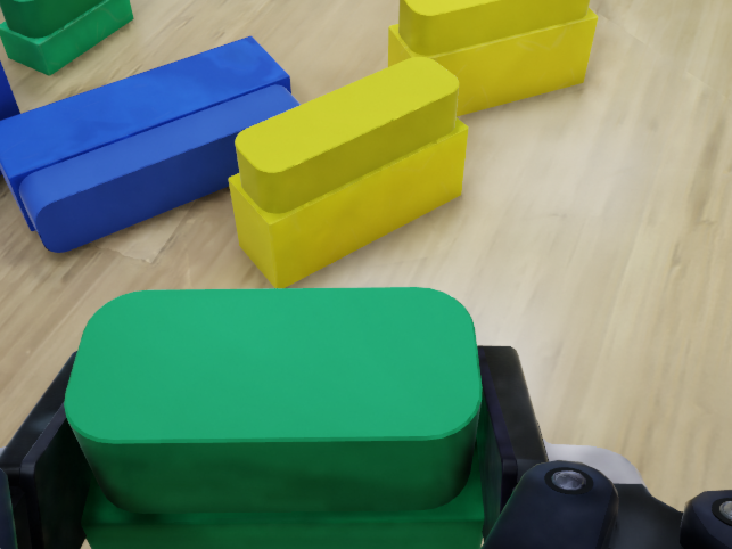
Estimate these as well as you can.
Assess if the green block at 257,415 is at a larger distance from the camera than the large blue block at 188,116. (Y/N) N
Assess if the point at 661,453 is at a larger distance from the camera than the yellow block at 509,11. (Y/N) N
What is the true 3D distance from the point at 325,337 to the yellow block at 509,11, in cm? 28.6 cm
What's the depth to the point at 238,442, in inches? 4.6 in
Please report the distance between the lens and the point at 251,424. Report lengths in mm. 117 mm
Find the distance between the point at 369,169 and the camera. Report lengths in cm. 32.3 cm
